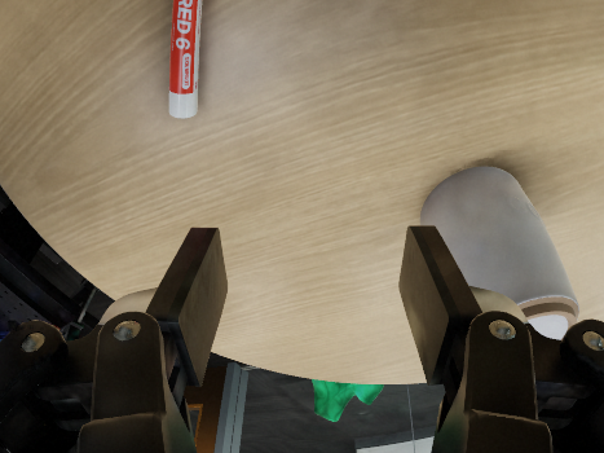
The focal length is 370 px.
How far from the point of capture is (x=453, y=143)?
0.784 feet

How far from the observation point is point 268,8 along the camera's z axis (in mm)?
186

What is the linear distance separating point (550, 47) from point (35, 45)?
34.8 centimetres

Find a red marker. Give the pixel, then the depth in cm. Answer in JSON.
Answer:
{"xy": [188, 79], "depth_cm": 20.1}

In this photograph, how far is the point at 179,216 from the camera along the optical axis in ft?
0.970

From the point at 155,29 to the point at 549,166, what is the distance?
0.295 m

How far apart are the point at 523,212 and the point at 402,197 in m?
0.092

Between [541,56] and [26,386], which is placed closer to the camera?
[26,386]

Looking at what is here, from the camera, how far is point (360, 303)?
36.3cm

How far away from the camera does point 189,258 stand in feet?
0.278

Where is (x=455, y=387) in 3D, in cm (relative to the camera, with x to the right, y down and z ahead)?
(3.0, 3.2, 6.5)

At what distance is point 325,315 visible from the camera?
1.241ft

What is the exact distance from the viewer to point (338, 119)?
0.766 ft

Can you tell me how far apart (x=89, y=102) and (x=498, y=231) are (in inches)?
11.19

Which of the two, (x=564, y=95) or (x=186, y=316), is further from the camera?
(x=564, y=95)

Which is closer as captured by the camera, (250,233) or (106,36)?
(106,36)

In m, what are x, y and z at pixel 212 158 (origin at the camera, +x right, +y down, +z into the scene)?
(-0.063, -0.048, 0.257)

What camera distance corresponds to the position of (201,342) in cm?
7.9
